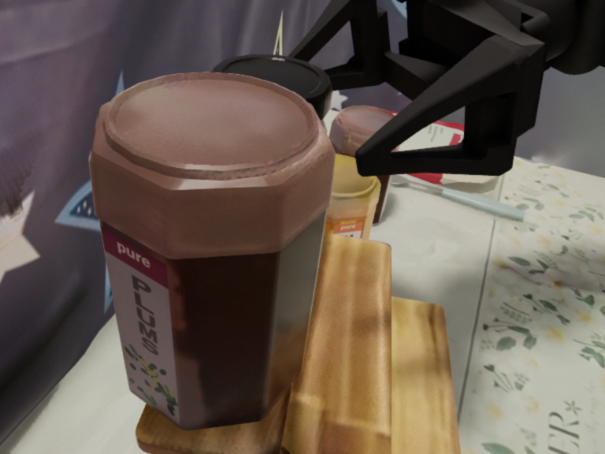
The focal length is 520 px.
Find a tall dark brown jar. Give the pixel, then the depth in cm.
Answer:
(220, 334), 15.6 cm

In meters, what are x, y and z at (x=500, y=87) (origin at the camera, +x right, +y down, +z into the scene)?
(0.084, -0.060, 0.224)

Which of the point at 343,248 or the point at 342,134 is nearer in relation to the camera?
the point at 343,248

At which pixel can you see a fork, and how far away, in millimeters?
(511,210), 589 millimeters

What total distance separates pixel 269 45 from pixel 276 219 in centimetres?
49.1

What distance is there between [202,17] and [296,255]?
1.128ft

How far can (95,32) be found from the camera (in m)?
0.313

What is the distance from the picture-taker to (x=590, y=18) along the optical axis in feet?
0.894

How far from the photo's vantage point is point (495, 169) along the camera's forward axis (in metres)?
0.258

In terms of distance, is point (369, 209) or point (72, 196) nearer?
point (72, 196)

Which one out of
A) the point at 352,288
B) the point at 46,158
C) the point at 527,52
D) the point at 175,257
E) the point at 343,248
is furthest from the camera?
the point at 343,248

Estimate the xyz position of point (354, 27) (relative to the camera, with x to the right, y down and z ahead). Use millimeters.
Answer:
(31, -118, 308)

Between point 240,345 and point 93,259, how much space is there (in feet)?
0.855

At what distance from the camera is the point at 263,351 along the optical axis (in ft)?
0.541

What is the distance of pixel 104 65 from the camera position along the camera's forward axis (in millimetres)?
336

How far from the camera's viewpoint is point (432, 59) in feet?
1.045

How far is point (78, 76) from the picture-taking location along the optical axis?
307 millimetres

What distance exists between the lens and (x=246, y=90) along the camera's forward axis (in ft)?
0.540

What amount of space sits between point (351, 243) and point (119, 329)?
0.708 feet
